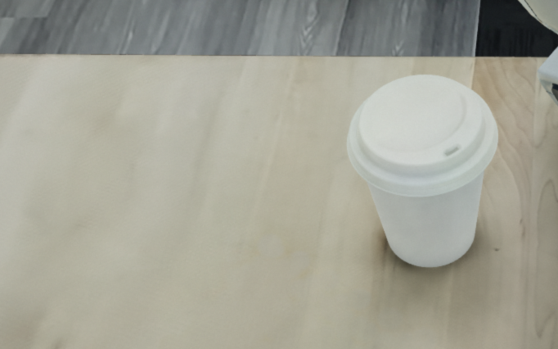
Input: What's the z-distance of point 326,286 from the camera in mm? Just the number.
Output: 603
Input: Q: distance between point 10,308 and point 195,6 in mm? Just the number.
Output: 1614
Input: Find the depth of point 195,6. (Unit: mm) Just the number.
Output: 2184
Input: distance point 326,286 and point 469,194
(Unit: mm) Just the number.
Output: 110
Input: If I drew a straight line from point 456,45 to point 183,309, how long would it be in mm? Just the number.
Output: 1457
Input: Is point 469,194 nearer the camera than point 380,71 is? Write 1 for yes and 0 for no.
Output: 1
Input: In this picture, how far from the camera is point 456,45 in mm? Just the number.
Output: 1968
